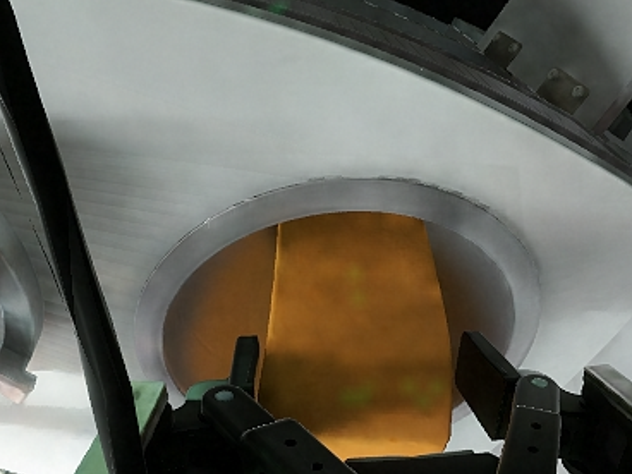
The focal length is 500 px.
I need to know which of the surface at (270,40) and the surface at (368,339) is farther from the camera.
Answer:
the surface at (368,339)
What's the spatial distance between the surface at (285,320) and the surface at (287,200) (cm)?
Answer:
about 3.6 cm
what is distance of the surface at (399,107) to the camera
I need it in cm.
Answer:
about 13.3 cm
